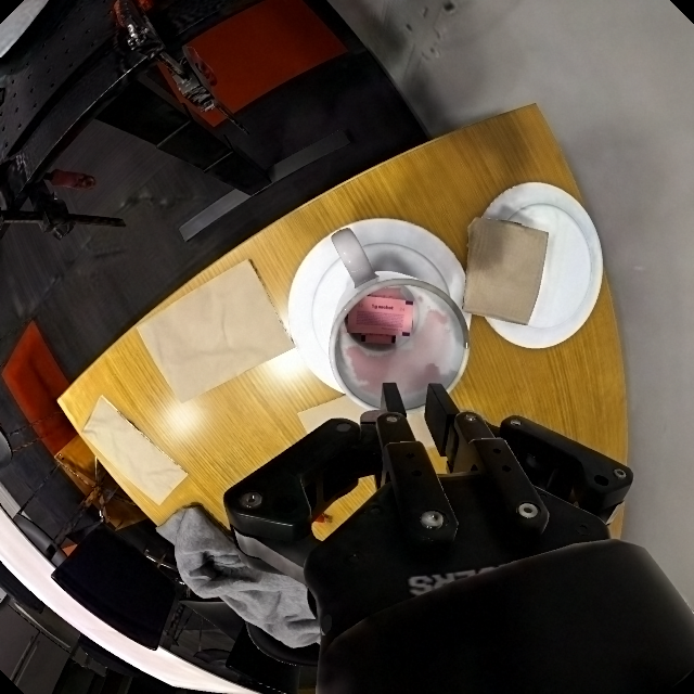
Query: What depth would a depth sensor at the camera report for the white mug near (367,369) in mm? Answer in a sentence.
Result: The white mug near (367,369) sits about 266mm away.
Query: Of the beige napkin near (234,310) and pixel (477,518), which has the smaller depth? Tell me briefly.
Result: pixel (477,518)
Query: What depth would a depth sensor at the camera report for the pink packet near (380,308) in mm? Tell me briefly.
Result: 299mm from the camera.
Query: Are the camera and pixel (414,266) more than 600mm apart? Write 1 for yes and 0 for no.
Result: 0
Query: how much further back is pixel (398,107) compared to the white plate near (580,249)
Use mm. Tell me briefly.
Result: Just about 604mm.
